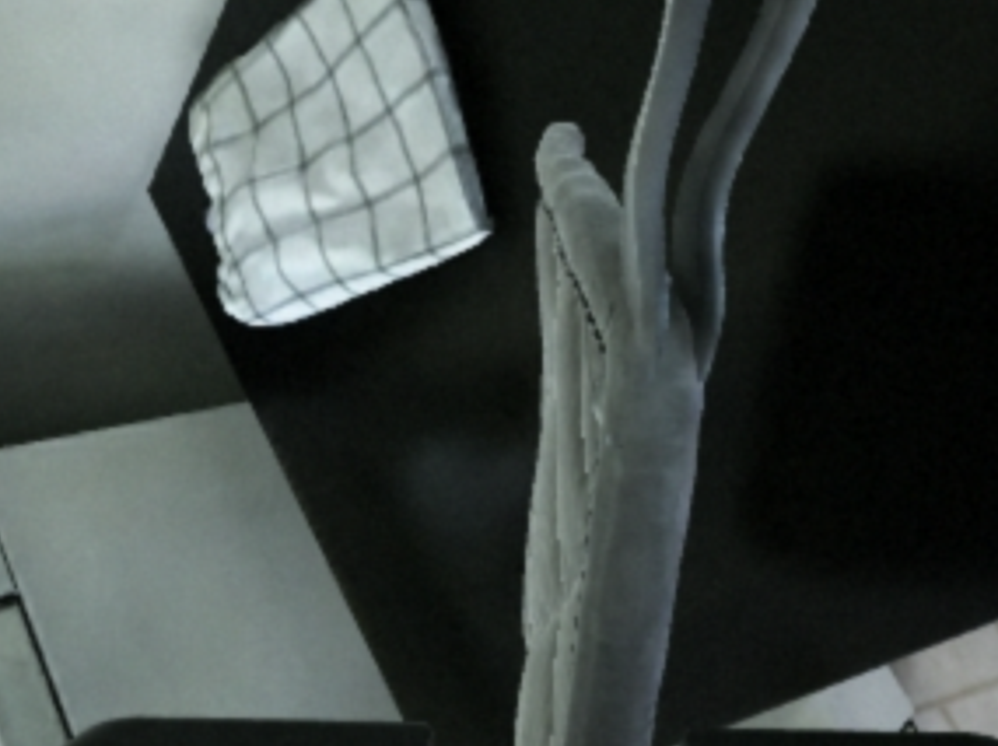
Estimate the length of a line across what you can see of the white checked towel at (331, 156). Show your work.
Actual span: about 15.0 cm
Edge pixels: (297, 8), (364, 292)
Apparent span = sqrt((364 - 297)^2 + (292 - 8)^2) = 292 px
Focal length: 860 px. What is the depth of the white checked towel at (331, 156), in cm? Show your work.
Distance from the camera = focal length * actual span / apparent span = 860 * 15.0 / 292 = 44.2 cm
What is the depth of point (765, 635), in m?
0.356
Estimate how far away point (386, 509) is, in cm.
51.3
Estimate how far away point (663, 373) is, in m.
0.081
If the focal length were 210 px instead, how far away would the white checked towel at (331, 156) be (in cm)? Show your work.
Distance from the camera = focal length * actual span / apparent span = 210 * 15.0 / 292 = 10.8 cm
